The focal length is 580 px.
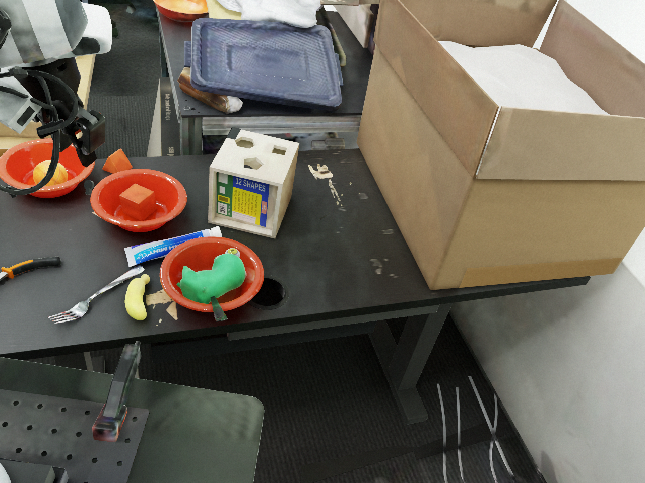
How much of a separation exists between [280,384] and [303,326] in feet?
2.503

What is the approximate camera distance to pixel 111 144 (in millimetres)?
2509

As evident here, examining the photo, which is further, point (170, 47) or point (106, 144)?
point (106, 144)

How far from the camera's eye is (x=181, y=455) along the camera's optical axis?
1.960ft

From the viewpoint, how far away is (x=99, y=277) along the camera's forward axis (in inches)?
39.95

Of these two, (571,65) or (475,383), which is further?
(475,383)

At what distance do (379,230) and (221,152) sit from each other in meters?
0.363

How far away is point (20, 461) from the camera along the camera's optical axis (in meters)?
0.567

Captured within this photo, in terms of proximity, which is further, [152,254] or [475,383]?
[475,383]

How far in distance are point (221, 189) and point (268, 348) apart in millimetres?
851

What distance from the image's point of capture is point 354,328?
43.90 inches

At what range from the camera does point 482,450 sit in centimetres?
168.7

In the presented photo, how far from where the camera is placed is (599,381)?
1.369 m

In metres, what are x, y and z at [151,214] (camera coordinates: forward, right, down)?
(1.150, -0.339, -0.055)

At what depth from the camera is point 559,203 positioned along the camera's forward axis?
3.361ft

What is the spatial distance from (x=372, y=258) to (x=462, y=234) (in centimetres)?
20.4

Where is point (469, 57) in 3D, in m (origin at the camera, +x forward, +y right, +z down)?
(1.250, 0.318, -0.398)
